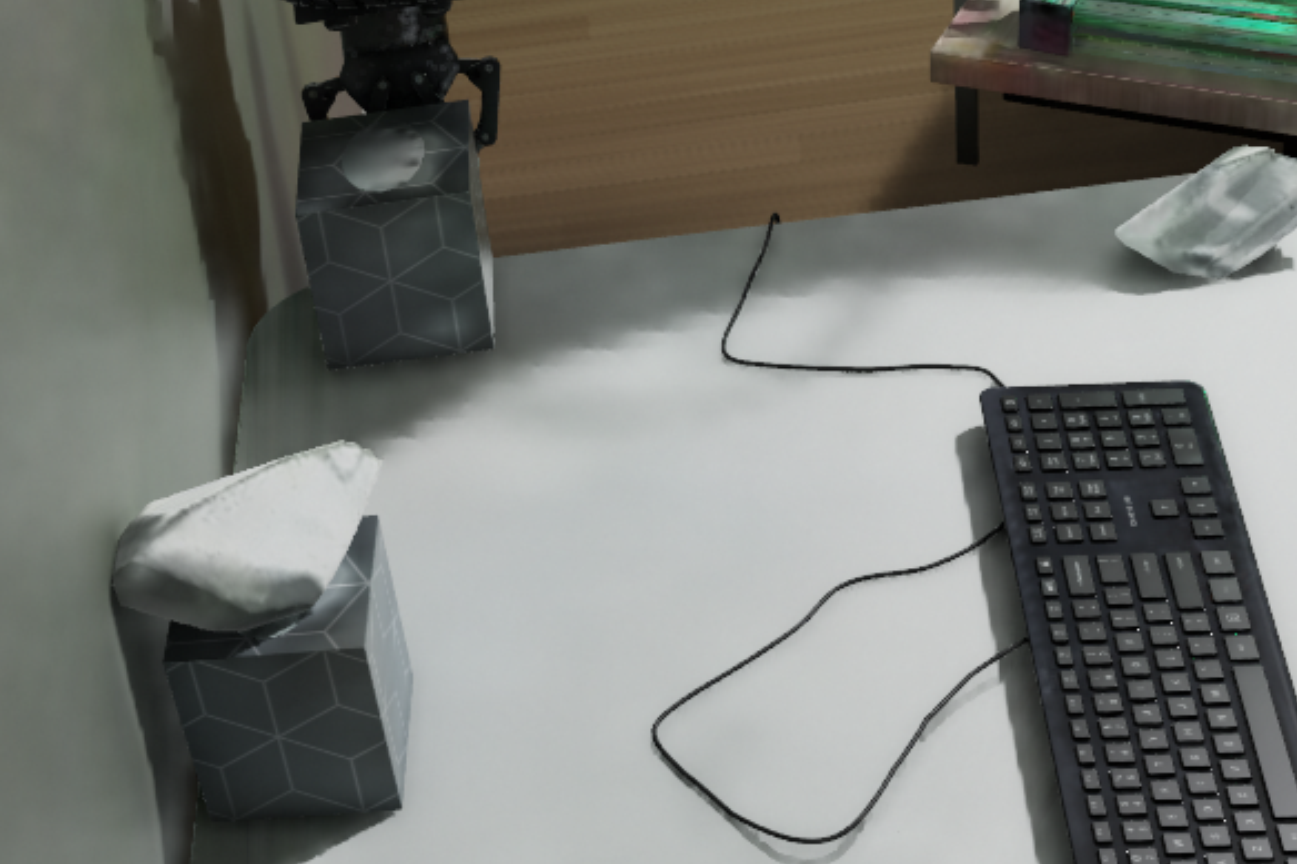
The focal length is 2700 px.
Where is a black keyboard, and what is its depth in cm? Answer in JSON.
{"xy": [1142, 678], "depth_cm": 149.3}
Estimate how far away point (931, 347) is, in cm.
176.6
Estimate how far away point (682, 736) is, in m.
1.55
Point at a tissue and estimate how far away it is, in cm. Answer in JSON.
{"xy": [258, 536], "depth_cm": 146.1}
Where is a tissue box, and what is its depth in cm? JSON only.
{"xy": [423, 194], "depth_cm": 176.9}
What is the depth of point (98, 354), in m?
1.46
